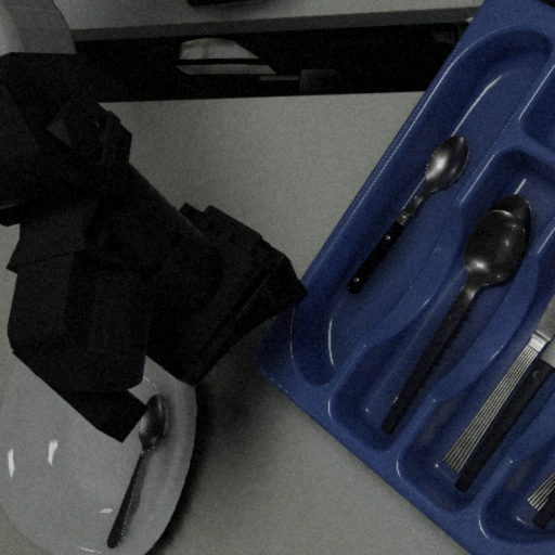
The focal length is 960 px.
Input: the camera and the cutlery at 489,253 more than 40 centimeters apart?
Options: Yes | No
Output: Yes
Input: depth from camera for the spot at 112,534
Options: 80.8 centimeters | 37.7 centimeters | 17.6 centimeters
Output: 80.8 centimeters
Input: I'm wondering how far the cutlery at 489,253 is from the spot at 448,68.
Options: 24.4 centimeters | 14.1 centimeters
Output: 14.1 centimeters
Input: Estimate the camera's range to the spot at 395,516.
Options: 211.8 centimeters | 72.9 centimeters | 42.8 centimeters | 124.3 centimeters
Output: 72.9 centimeters
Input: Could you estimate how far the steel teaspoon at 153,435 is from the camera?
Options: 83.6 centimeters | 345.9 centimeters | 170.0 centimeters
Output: 83.6 centimeters
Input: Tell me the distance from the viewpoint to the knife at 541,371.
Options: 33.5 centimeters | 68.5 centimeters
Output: 68.5 centimeters
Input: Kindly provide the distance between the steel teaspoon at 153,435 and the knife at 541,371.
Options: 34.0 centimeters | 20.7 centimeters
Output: 34.0 centimeters
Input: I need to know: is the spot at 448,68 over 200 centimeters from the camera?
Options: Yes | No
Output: No
